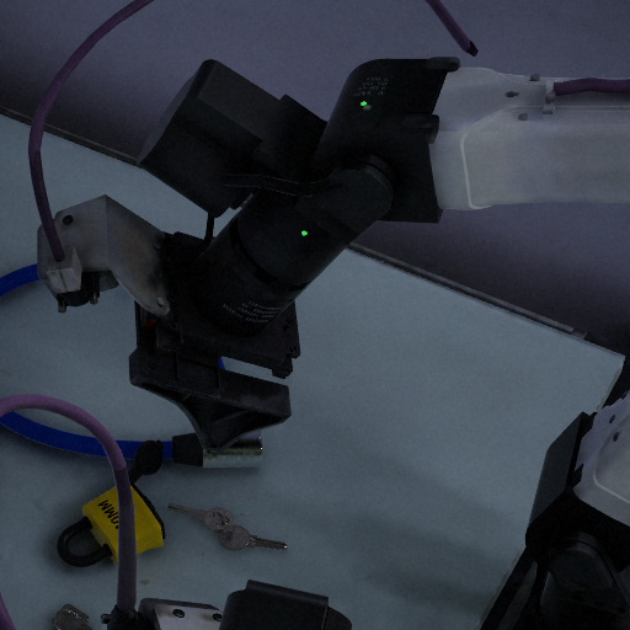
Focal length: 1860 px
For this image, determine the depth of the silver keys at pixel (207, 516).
Approximately 1.24 metres.

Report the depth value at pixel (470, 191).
Approximately 0.94 metres.

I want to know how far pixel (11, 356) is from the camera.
Approximately 1.33 metres.

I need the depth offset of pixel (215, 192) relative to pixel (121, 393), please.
Approximately -0.32 metres.

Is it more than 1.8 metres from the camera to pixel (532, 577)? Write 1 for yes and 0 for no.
0

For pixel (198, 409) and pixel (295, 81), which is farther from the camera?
Pixel (295, 81).

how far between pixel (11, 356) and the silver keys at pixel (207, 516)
Approximately 0.20 metres.

